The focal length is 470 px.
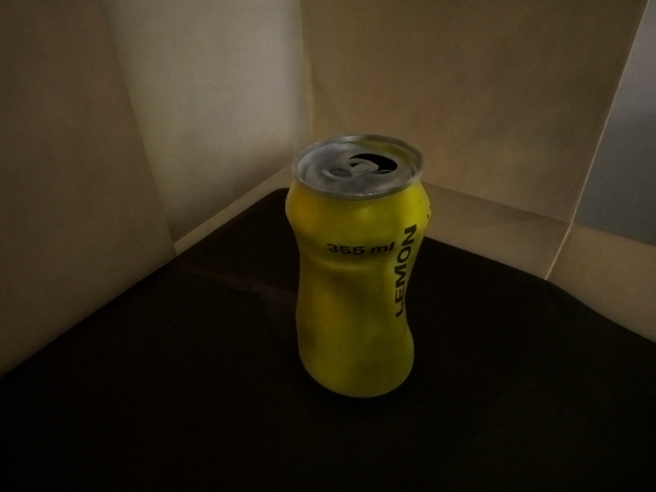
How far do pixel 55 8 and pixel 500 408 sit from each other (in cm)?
29.5

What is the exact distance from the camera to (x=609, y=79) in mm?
301

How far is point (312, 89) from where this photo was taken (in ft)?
1.438

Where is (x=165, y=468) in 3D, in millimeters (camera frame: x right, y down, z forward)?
(-76, 104, 222)

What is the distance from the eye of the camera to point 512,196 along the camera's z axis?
1.254ft

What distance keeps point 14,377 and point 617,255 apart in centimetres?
41.4

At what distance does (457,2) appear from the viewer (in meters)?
0.327

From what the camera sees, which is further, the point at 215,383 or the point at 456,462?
the point at 215,383

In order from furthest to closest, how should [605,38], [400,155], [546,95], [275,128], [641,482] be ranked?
[275,128] → [546,95] → [605,38] → [641,482] → [400,155]

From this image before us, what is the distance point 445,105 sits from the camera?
0.373 m

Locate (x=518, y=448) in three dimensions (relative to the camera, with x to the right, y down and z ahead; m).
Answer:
(0.093, 0.098, 0.230)

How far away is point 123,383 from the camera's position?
0.260m

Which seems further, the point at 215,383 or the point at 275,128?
the point at 275,128

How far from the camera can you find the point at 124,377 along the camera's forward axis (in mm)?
263

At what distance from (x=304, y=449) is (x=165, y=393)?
84 millimetres

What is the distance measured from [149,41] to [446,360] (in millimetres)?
291

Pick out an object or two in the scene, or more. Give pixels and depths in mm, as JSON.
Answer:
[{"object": "yellow can", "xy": [384, 209], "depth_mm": 176}]

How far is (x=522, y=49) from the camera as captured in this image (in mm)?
320
